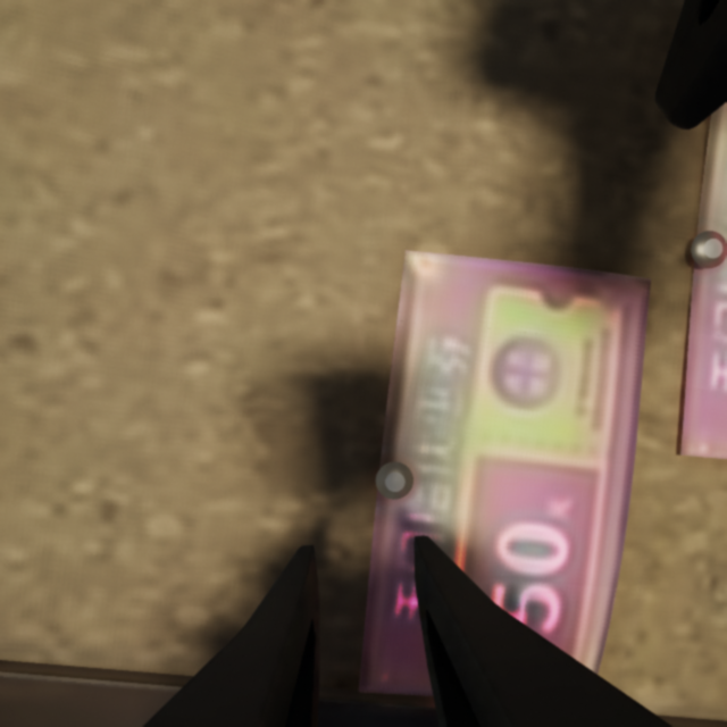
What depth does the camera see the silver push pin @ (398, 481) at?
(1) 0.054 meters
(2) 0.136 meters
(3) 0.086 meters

2

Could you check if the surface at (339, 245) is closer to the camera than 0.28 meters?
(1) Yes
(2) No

1

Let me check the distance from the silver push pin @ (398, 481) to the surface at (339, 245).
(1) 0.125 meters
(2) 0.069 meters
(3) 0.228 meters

2

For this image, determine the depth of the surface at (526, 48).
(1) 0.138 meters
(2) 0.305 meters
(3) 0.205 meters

1

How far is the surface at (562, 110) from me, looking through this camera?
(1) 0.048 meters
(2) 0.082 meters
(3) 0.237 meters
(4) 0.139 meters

4

